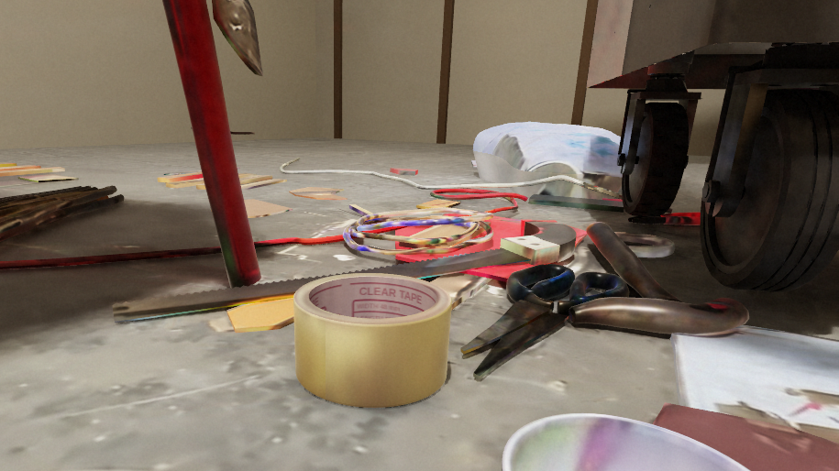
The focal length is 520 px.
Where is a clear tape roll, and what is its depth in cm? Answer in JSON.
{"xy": [369, 361], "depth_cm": 29.0}
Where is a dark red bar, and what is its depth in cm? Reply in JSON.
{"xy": [200, 39], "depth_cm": 43.4}
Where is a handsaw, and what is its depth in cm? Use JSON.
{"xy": [536, 249], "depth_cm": 55.3}
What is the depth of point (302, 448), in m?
0.263
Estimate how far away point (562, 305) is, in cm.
43.1
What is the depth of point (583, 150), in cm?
104.5
